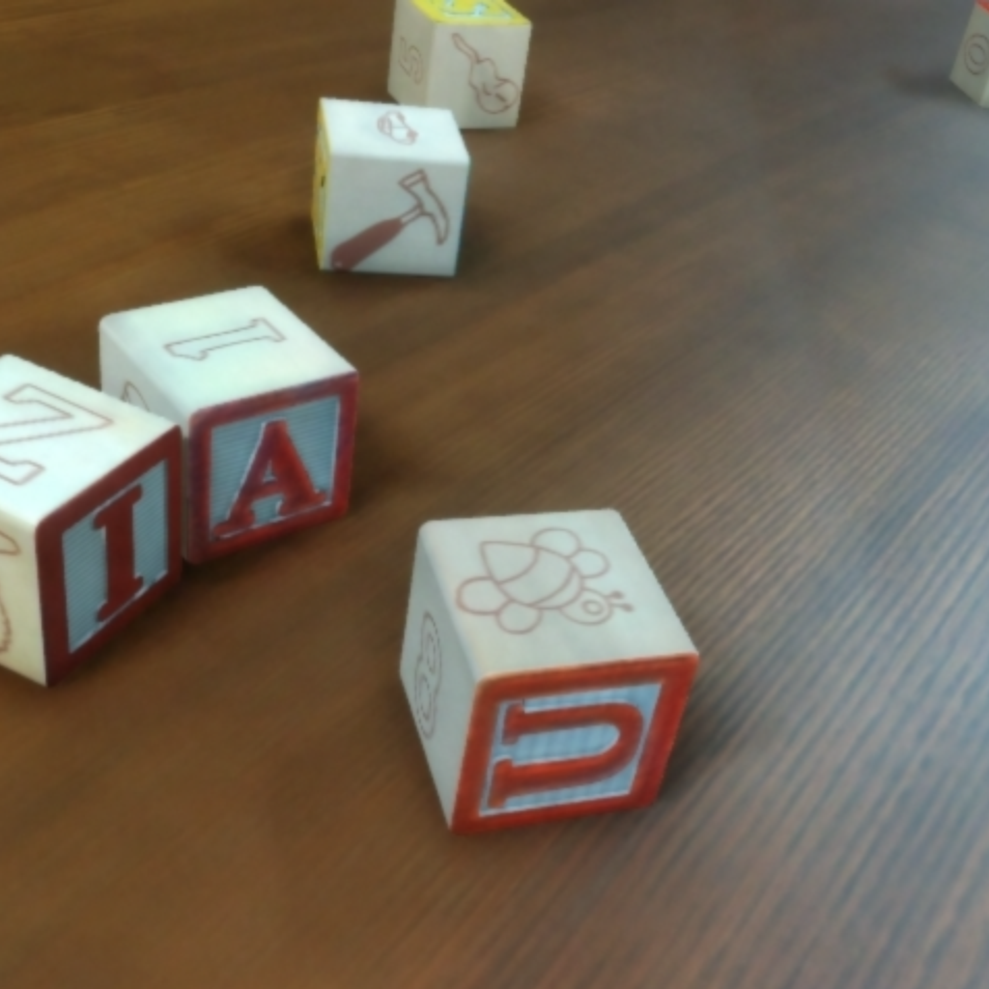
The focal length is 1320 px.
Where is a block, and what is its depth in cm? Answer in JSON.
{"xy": [36, 471], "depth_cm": 17.2}
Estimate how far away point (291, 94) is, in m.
0.374
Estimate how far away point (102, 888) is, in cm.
15.8
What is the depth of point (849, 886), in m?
0.178
